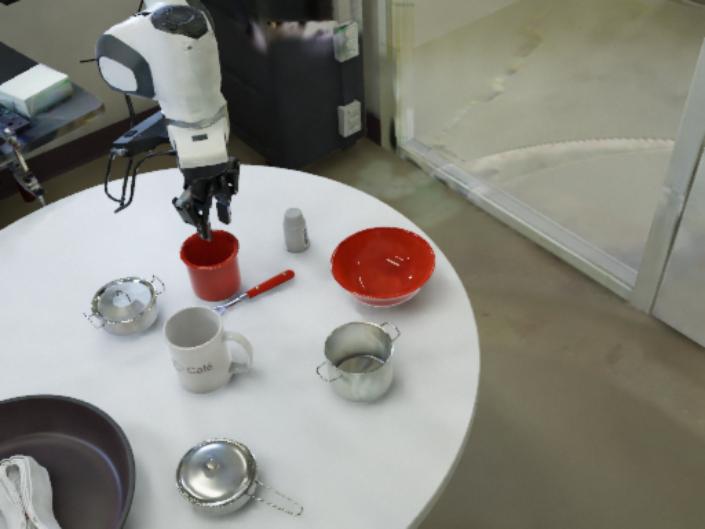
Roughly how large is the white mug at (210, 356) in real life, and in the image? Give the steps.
Physical size ≈ 12.3 cm
Edges: (179, 310), (227, 382)
Size in the image = √((227 − 179)² + (382 − 310)²) = 87 px
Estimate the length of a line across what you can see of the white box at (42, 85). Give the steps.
Physical size ≈ 12.6 cm
Edges: (5, 106), (64, 74)
Size in the image = √((64 − 5)² + (106 − 74)²) = 67 px
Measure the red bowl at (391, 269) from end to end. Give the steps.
Physical size ≈ 16.0 cm
Edges: (330, 267), (434, 267)
Size in the image = 434 − 330 = 104 px
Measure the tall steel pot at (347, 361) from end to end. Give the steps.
Physical size ≈ 11.2 cm
Edges: (349, 400), (364, 321)
Size in the image = √((364 − 349)² + (400 − 321)²) = 80 px
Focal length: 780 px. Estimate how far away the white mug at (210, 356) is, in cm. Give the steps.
Distance = focal length × physical size / size in the image = 780 × 12.3 / 87 = 110.3 cm
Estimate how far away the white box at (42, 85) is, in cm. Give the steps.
Distance = focal length × physical size / size in the image = 780 × 12.6 / 67 = 146.7 cm
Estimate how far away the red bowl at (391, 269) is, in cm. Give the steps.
Distance = focal length × physical size / size in the image = 780 × 16.0 / 104 = 120.0 cm
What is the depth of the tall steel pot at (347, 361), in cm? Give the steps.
Distance = focal length × physical size / size in the image = 780 × 11.2 / 80 = 109.2 cm
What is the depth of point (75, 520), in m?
0.953
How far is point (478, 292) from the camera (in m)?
2.250
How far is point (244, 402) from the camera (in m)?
1.079
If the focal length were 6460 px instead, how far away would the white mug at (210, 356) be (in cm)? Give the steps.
Distance = focal length × physical size / size in the image = 6460 × 12.3 / 87 = 913.3 cm
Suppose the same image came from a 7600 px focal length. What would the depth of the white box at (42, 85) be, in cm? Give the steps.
Distance = focal length × physical size / size in the image = 7600 × 12.6 / 67 = 1429.3 cm
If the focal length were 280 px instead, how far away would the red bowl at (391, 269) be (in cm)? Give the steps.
Distance = focal length × physical size / size in the image = 280 × 16.0 / 104 = 43.1 cm
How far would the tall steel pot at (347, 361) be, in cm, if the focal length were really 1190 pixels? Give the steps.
Distance = focal length × physical size / size in the image = 1190 × 11.2 / 80 = 166.6 cm
